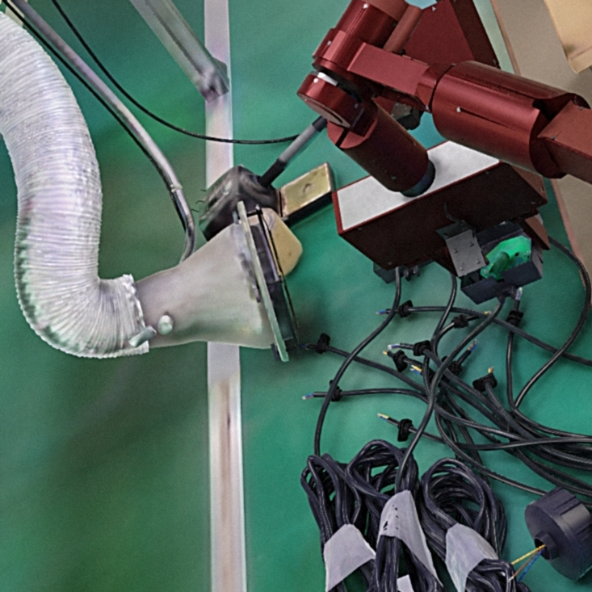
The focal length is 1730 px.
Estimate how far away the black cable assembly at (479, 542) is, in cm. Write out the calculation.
True size: about 6.3 cm
Opposite edges: (441, 558), (507, 532)
Apparent size = sqrt((507 - 441)^2 + (558 - 532)^2) = 71 px
Depth = focal length * true size / apparent size = 1730 * 6.3 / 71 = 153.5 cm
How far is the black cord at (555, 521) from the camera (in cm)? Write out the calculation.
True size: about 7.1 cm
Opposite edges: (554, 487), (557, 571)
Apparent size = sqrt((557 - 554)^2 + (571 - 487)^2) = 84 px
Depth = focal length * true size / apparent size = 1730 * 7.1 / 84 = 146.2 cm
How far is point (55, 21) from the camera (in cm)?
304.3
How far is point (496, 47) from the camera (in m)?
2.121
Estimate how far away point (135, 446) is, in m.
1.906
